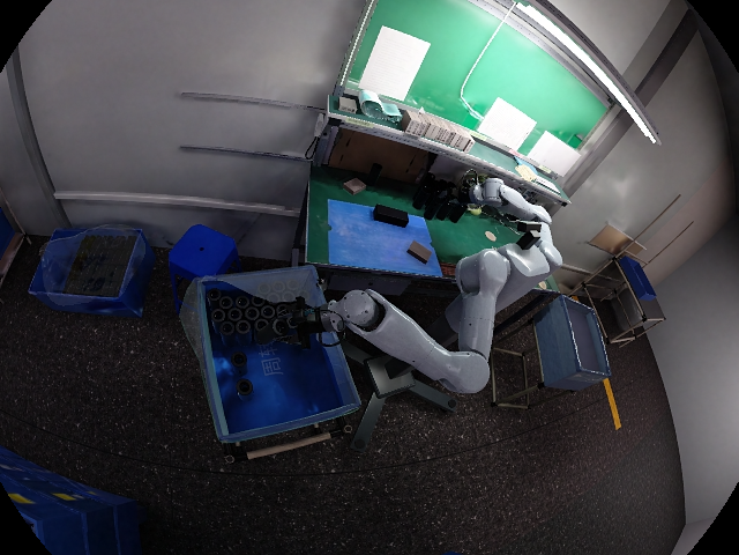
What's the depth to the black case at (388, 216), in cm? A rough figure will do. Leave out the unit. 125
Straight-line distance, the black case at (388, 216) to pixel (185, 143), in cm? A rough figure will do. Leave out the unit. 111
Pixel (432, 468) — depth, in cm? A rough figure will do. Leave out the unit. 155
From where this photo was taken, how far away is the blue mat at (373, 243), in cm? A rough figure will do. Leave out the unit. 119
